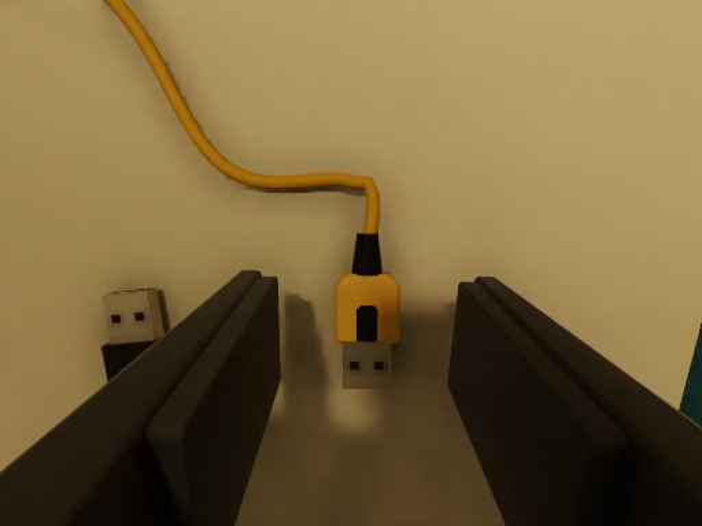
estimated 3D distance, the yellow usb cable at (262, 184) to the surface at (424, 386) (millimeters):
67
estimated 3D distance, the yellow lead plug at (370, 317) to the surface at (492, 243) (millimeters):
37
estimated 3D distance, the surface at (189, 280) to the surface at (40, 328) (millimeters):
43
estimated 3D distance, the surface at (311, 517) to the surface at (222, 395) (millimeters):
86
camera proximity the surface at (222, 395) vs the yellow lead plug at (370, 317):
surface at (222, 395)
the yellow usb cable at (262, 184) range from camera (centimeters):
9
